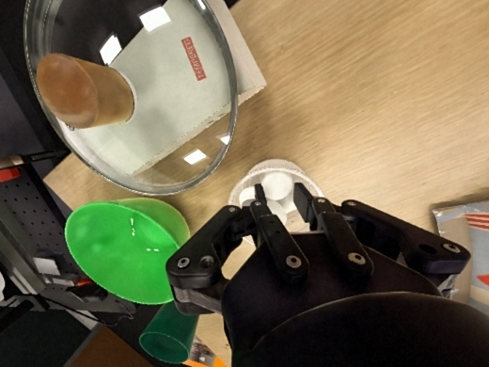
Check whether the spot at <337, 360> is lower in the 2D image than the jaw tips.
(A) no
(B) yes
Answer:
(B) yes
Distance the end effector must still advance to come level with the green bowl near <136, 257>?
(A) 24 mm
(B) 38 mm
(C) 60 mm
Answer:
(C) 60 mm
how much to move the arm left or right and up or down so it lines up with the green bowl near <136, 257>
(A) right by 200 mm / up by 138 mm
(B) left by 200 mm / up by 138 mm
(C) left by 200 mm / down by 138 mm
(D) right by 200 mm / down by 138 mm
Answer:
(C) left by 200 mm / down by 138 mm
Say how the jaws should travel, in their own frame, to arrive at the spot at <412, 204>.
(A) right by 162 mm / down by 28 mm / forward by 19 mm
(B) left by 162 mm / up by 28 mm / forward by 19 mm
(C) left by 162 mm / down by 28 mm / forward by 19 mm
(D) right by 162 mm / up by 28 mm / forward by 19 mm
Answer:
(A) right by 162 mm / down by 28 mm / forward by 19 mm
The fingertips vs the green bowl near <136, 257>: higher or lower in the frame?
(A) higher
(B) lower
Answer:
(A) higher
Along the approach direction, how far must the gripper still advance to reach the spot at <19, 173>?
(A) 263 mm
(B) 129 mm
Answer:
(B) 129 mm
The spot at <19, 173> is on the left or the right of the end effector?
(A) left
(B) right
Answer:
(A) left
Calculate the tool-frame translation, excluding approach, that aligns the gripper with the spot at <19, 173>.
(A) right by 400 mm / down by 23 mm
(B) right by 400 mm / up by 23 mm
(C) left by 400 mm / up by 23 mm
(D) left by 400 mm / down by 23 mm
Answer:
(D) left by 400 mm / down by 23 mm
